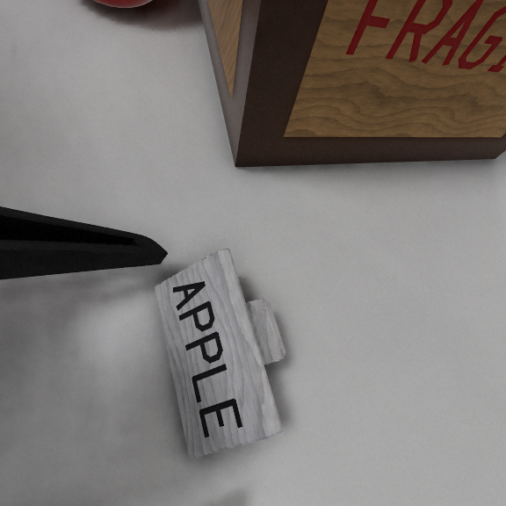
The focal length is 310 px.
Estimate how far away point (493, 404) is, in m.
0.158
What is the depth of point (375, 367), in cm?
14.8
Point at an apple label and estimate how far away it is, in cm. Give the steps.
Position in the image: (227, 404)
Edges: (206, 256), (245, 444)
Size in the image = sqrt((245 - 206)**2 + (444 - 256)**2) = 192 px
Physical size ~ 6.6 cm
Distance from the camera = focal length * physical size / size in the image = 310 * 6.6 / 192 = 10.7 cm
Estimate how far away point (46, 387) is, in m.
0.111
